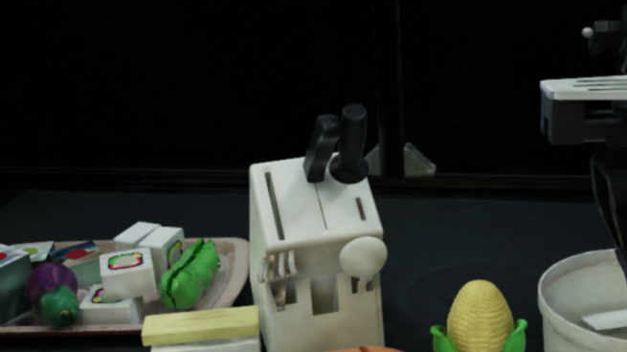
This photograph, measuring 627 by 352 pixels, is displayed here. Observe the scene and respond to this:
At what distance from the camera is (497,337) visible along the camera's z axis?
52.0cm

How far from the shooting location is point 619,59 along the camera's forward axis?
0.53 meters

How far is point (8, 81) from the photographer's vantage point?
934 mm

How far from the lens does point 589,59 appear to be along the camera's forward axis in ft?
2.59

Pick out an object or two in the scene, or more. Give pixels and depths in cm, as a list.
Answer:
- toy kitchen knife (313, 167): 54.9 cm
- green toy pea pod (189, 279): 66.3 cm
- yellow block (179, 328): 59.0 cm
- utensil (281, 281): 55.8 cm

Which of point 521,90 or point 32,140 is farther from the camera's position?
point 32,140

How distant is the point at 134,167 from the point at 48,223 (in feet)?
0.38

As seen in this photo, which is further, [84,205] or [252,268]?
[84,205]

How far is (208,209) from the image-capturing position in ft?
2.84

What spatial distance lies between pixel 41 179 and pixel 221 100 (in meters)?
0.21

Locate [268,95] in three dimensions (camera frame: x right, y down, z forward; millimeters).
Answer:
(-43, -77, 871)

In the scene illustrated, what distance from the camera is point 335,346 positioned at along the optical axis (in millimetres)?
585

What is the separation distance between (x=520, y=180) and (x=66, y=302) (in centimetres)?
41.0

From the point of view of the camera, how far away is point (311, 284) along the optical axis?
0.57 m

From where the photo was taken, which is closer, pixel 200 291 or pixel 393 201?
pixel 200 291

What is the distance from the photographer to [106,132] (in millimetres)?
928

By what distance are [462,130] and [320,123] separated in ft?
1.12

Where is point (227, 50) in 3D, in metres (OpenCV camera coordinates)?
(-0.081, -0.118, 0.865)
